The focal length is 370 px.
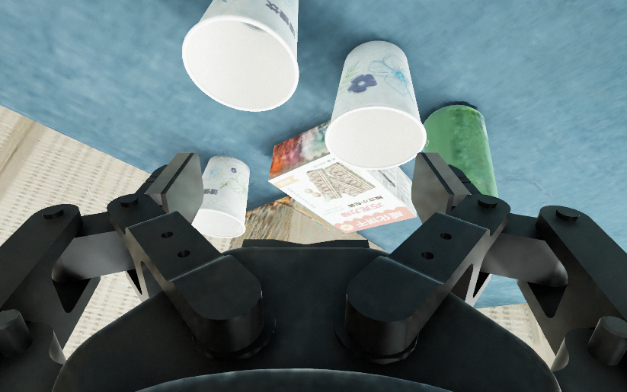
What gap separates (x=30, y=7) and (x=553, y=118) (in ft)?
1.536

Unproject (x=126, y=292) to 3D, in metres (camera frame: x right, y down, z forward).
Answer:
(-0.460, 0.238, 0.906)

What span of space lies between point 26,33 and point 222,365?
15.58 inches

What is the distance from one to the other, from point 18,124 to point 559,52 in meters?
1.173

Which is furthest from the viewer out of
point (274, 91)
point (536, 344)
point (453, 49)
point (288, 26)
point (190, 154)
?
point (536, 344)

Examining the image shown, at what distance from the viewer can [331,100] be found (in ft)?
1.176

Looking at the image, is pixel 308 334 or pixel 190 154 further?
pixel 190 154

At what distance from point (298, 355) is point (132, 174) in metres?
1.101

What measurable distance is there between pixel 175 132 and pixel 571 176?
0.448 metres

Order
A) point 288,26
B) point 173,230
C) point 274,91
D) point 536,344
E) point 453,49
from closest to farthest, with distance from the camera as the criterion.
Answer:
point 173,230
point 288,26
point 274,91
point 453,49
point 536,344

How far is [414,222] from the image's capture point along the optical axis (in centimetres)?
55.1

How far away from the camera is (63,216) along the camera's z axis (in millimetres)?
98

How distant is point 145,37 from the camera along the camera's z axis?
0.315 meters

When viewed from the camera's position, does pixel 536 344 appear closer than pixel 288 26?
No

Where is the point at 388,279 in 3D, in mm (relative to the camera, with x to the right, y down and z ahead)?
(13, 15, 67)

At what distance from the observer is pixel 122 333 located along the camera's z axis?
0.216 ft

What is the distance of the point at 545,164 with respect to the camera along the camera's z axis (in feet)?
1.348

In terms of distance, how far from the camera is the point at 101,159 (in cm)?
101.5

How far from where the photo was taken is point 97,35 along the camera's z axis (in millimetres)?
317

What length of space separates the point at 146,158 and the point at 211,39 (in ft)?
0.878

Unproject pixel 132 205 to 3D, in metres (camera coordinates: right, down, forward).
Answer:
(-0.051, 0.003, 0.103)

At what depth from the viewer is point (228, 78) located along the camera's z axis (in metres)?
0.266
